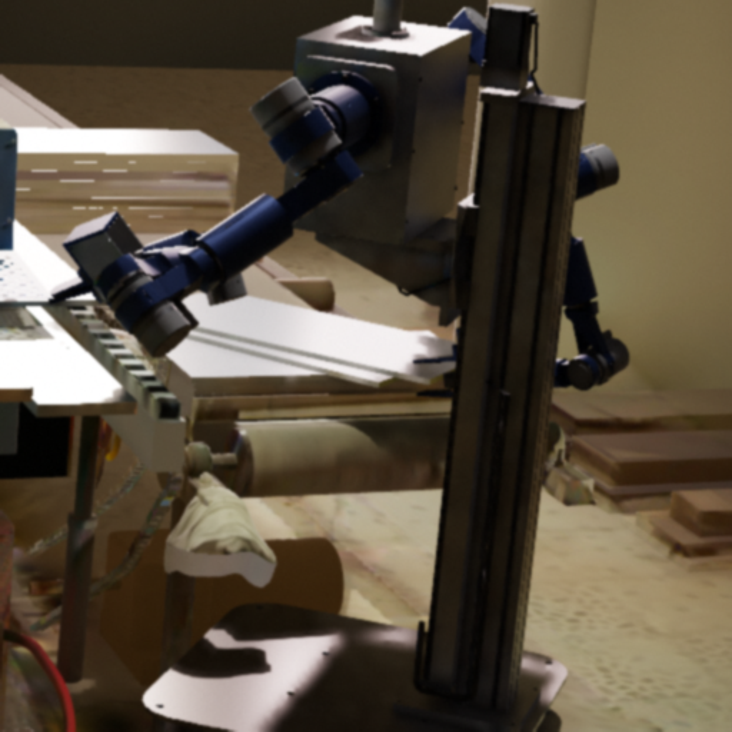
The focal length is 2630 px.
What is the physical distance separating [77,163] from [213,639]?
139.1 centimetres

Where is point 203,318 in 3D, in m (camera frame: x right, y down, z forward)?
(-0.264, -0.078, 4.279)

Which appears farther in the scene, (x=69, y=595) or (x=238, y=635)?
(x=238, y=635)

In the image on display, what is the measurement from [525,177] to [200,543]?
2.410 ft

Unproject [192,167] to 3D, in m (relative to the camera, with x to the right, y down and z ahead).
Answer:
(-0.346, -0.395, 5.237)

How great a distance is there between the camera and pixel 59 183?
5.135 meters

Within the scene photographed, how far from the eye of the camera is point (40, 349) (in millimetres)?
3505

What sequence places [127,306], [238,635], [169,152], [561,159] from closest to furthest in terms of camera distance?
[127,306], [561,159], [238,635], [169,152]

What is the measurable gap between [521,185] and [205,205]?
5.553 feet

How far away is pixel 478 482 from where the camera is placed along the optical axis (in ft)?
12.394

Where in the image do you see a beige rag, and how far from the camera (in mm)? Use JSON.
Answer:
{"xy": [189, 546], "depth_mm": 3890}

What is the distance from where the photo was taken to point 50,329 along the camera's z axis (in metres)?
3.607

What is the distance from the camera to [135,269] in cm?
324.9

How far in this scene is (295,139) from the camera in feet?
10.975

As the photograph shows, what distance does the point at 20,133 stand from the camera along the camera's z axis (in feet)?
17.278

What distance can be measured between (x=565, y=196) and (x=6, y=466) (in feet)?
2.803

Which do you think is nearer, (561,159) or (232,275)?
(232,275)

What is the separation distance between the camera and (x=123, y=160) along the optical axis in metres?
5.175

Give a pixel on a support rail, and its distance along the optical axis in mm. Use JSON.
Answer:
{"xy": [142, 429], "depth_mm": 3401}
